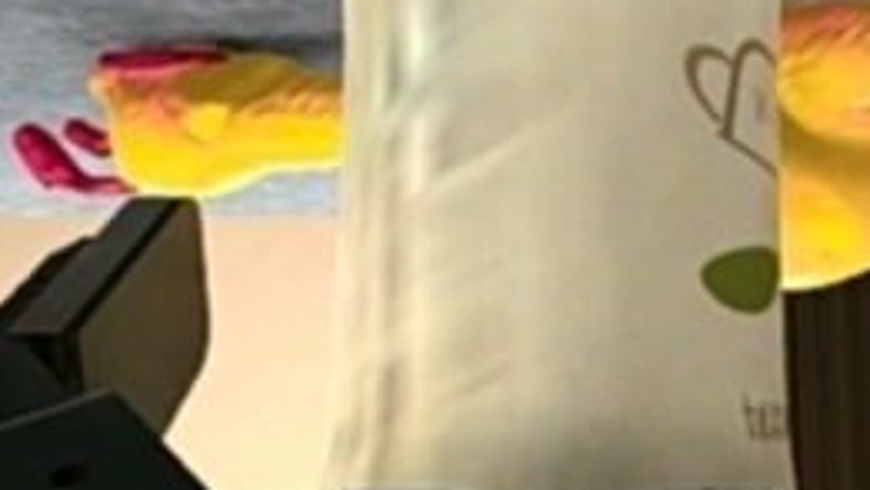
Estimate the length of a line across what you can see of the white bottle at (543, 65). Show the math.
Actual size: about 5.3 cm
Endpoints: (343, 65), (775, 65)
Apparent size = 775 - 343 = 432 px
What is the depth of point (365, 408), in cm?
13.4
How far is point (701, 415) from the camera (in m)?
0.13
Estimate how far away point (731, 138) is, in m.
0.14
